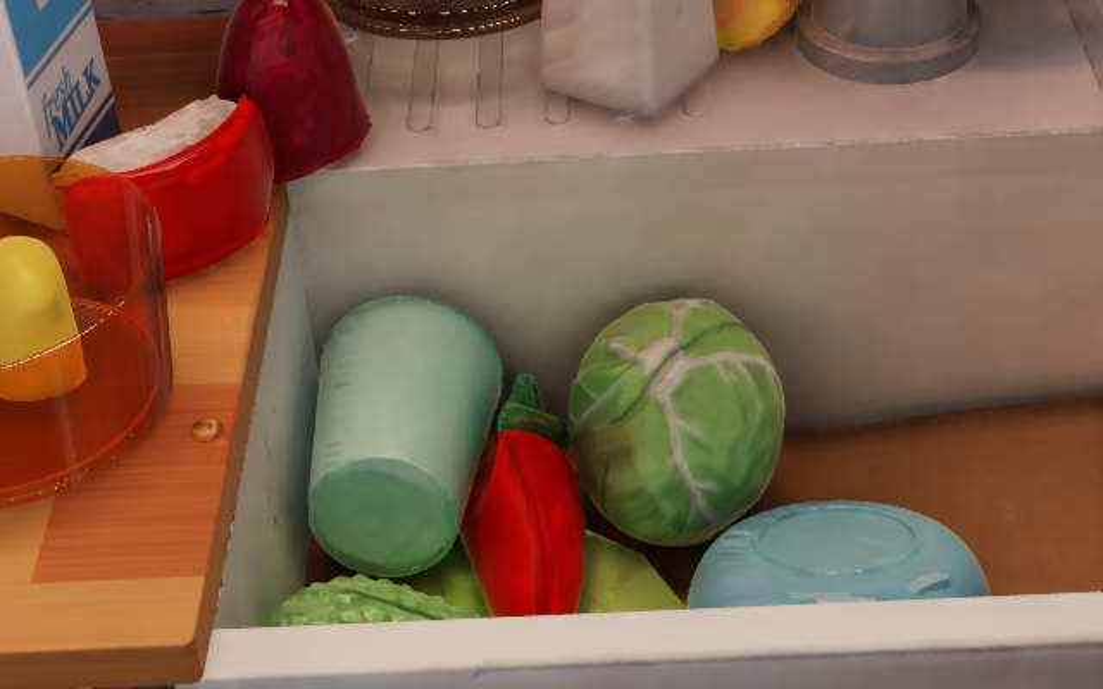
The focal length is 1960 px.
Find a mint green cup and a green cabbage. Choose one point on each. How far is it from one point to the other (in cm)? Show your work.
Mint green cup: pixel (380, 488), depth ≈ 47.8 cm
Green cabbage: pixel (700, 402), depth ≈ 48.9 cm
Offset across the image ≈ 8.2 cm
Depth offset = 48.9 − 47.8 = 1.1 cm
Total distance = √(offset across the image² + depth offset²) = √(8.2² + 1.1²) = 8.3 cm
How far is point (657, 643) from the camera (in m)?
0.384
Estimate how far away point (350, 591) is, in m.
0.442
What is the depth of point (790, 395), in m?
0.549
